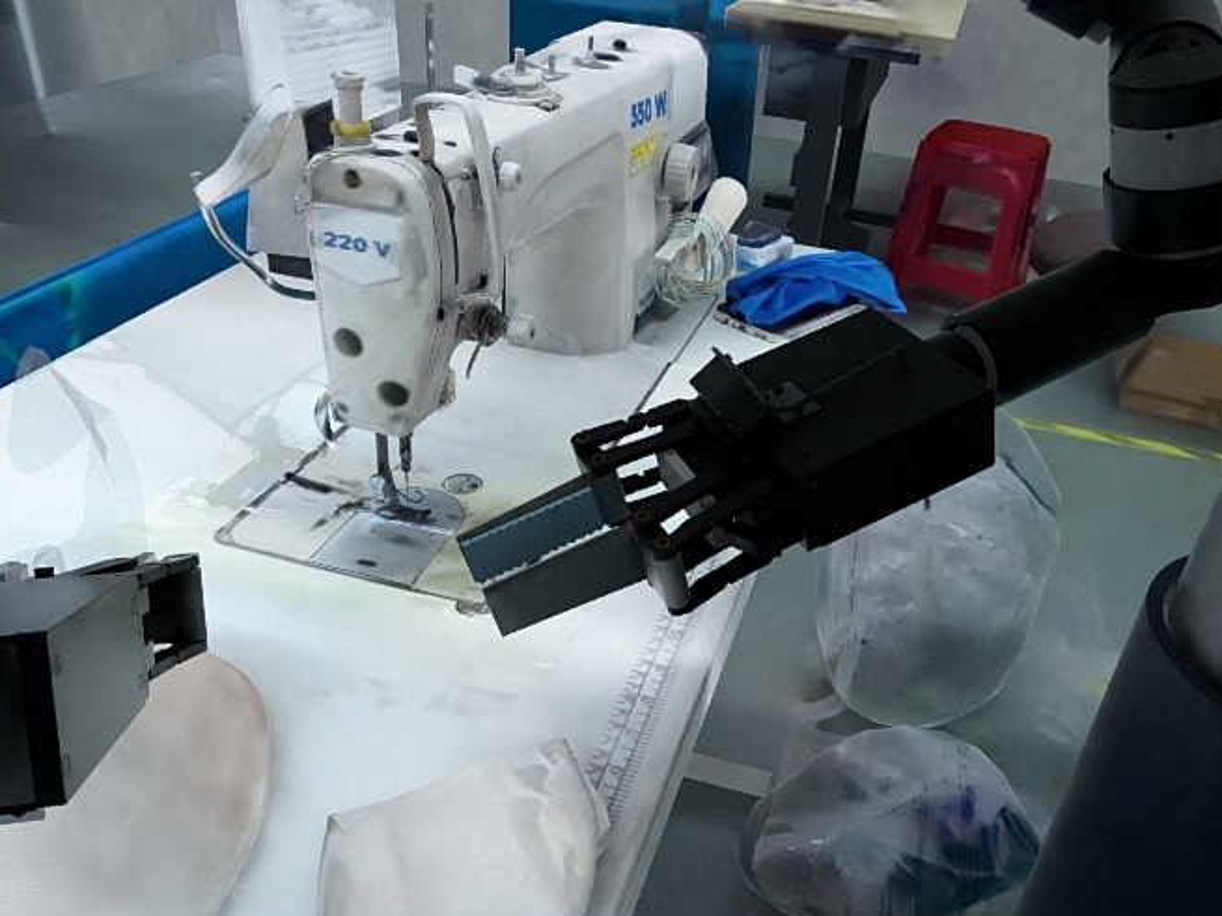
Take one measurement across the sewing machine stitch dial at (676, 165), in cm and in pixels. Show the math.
Physical size ~ 4.4 cm
Endpoints: (671, 199), (680, 143)
Apparent size = sqrt((680 - 671)**2 + (199 - 143)**2) = 57 px
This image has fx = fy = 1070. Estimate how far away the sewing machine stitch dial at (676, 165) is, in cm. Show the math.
Distance = focal length * physical size / apparent size = 1070 * 4.4 / 57 = 82.6 cm
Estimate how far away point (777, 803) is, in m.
1.29
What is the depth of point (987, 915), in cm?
120.2
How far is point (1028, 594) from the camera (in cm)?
146.5
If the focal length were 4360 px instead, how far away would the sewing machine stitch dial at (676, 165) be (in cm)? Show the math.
Distance = focal length * physical size / apparent size = 4360 * 4.4 / 57 = 336.6 cm
